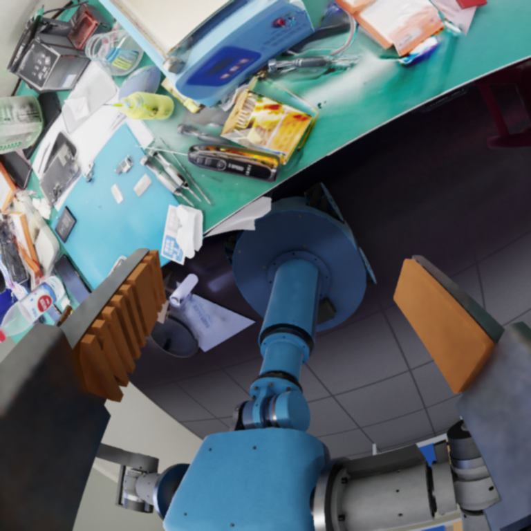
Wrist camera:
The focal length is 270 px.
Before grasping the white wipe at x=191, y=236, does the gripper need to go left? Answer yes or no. Yes.
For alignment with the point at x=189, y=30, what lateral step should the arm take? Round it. Left by 7 cm.
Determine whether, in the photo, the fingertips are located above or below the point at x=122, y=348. Above.
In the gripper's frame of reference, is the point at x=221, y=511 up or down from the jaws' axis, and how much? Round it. Down by 42 cm.
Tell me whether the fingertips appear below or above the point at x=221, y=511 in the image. Above.
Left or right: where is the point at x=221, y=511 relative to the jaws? Left.
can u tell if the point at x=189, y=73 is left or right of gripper Left.
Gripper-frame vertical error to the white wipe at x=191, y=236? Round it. Down by 10 cm.
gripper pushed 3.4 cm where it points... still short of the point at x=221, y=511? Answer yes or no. No.
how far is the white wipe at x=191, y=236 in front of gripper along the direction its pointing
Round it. 30 cm.
